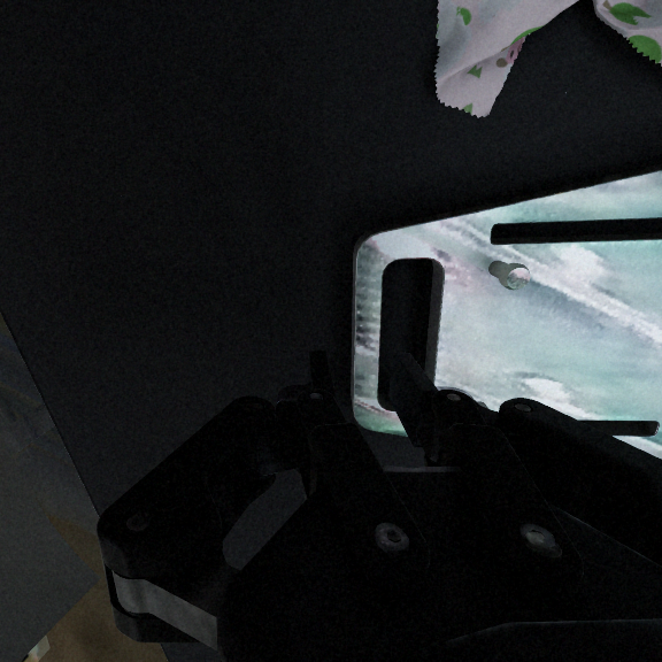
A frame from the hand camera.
**Question:** How much further along its pointing direction must the tool tip go to reach the level of the spot at pixel [532, 13]?
**Answer:** Roughly 4.8 centimeters.

**Question:** How much must you move, and which ways, to put your fingers on the spot at pixel [639, 13]?
**Answer:** Right: 11.9 centimeters / up: 14.4 centimeters / forward: 5.0 centimeters.

**Question:** To line the hand up with the spot at pixel [532, 13], how far left or right, and how far up or down?
**Answer:** Right: 7.3 centimeters / up: 14.3 centimeters.

